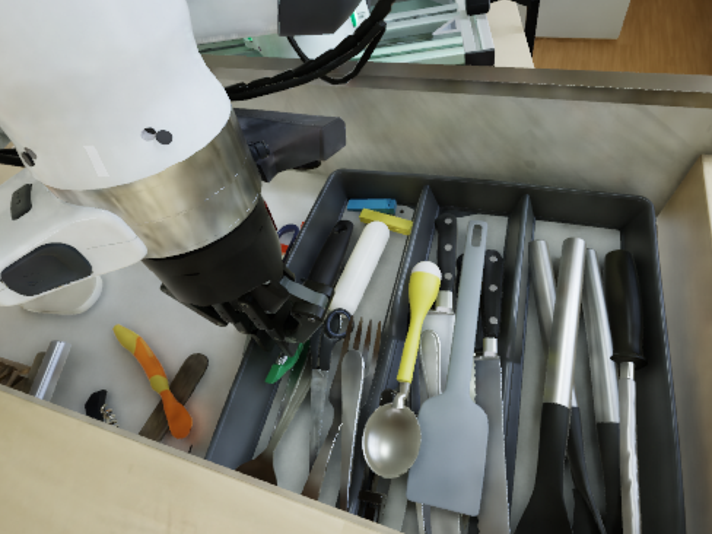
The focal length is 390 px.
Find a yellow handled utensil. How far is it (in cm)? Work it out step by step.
Location: (397, 453)
Endpoints: (384, 478), (427, 261)
Apparent size = sqrt((427 - 384)^2 + (478 - 261)^2) = 221 px
Real size ≈ 18.1 cm
Distance = focal length * real size / apparent size = 390 * 18.1 / 221 = 31.9 cm
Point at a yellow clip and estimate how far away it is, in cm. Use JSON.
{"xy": [390, 221], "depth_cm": 44.0}
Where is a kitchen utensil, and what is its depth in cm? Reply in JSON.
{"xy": [598, 352], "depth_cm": 32.7}
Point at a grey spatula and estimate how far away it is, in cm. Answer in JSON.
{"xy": [432, 471], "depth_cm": 29.8}
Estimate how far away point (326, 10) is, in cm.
20.3
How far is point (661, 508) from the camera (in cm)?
26.3
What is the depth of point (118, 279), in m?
0.475
